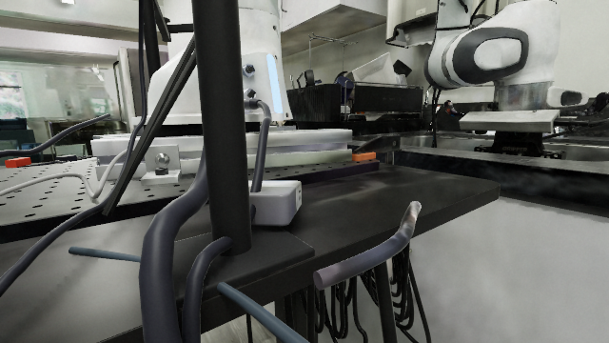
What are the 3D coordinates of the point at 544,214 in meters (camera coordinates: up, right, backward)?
(-0.058, 0.319, -0.366)

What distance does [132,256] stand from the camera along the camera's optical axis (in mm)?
157

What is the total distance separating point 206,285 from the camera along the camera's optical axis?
124 mm

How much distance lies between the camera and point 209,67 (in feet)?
0.426

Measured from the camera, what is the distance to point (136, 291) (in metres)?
0.129

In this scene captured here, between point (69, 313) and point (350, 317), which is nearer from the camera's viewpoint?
point (69, 313)

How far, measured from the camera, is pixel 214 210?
0.146 m

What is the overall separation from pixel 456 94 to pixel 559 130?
0.356 m

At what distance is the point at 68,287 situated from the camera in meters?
0.133

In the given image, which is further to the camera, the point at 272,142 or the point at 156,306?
the point at 272,142

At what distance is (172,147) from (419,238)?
455 millimetres

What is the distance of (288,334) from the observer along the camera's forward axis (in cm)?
8.1

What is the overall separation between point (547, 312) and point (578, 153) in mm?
512

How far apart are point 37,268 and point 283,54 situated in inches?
73.85

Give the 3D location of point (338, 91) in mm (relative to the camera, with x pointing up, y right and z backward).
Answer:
(240, 102, -831)

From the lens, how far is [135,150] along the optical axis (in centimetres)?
17.5

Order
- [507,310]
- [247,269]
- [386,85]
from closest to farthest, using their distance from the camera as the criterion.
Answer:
[247,269]
[507,310]
[386,85]
